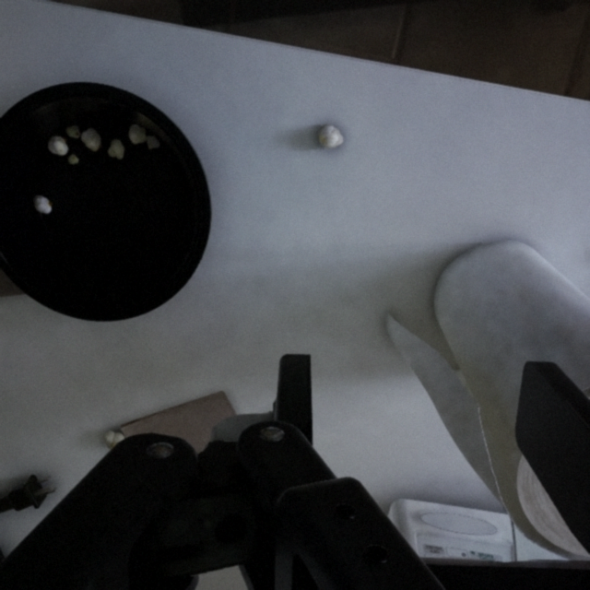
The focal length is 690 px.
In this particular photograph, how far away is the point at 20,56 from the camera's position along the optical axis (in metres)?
0.544

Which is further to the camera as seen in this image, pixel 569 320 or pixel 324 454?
pixel 324 454

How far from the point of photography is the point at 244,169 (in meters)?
0.559

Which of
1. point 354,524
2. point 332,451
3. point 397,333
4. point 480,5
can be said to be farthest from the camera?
point 480,5

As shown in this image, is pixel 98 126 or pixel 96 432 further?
pixel 96 432

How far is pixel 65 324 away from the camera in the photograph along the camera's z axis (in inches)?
23.92

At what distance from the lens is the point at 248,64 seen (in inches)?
21.08

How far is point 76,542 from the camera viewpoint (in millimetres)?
89

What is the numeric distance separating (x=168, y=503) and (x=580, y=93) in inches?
51.34

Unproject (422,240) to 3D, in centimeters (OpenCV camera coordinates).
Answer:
(10.5, -4.5, 56.6)

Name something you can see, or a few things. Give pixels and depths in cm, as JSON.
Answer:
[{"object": "black power cord", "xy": [29, 493], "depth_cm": 63.6}]

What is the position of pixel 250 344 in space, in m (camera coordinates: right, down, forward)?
(-0.039, 0.043, 0.602)

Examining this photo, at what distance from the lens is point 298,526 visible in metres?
0.089

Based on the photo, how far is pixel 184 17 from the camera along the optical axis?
1.235 m

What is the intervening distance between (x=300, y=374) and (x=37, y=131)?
45.8cm

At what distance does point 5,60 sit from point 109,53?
0.276 ft

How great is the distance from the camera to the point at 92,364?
61.7 cm

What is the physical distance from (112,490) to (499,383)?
0.300 meters
